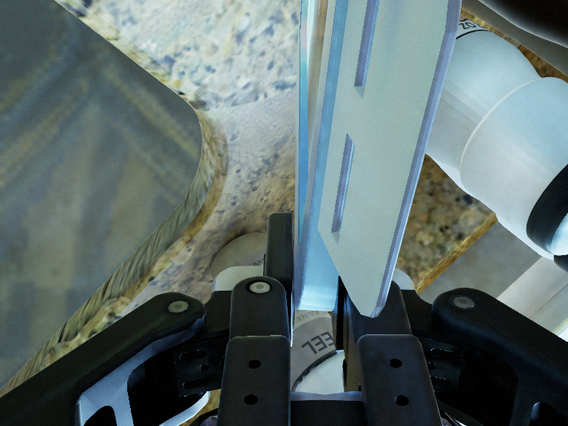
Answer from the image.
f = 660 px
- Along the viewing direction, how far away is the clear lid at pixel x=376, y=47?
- 10.0 centimetres
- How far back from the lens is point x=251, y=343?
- 12.3 centimetres
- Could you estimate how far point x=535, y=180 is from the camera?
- 31.3 centimetres
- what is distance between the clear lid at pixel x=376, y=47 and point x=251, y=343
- 5.8 centimetres
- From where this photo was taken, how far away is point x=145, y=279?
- 52.1 centimetres
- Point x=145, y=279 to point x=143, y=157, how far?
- 12.3 centimetres
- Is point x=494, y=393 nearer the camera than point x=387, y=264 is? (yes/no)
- no
